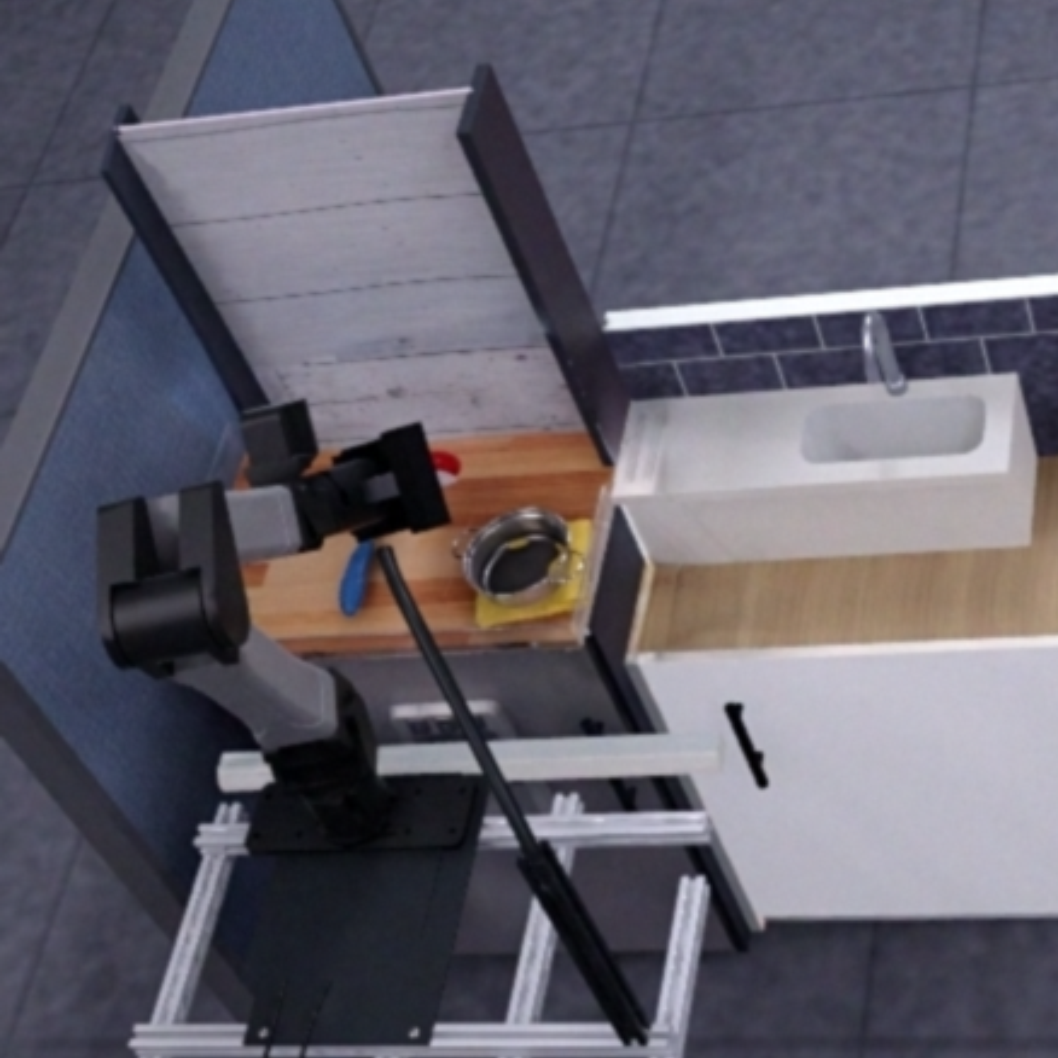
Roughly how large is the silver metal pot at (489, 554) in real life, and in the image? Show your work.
Physical span ≈ 9.8 cm
Opposite edges: (471, 584), (567, 531)
Span in the image = √((567 − 471)² + (584 − 531)²) = 110 px
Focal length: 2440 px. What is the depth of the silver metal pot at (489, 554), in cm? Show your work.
Depth = focal length × physical span / span in the image = 2440 × 9.8 / 110 = 217.4 cm
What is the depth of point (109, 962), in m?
2.812
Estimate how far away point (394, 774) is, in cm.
209.0
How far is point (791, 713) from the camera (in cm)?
229.7
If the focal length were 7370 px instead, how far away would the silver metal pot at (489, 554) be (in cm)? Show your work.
Depth = focal length × physical span / span in the image = 7370 × 9.8 / 110 = 656.6 cm
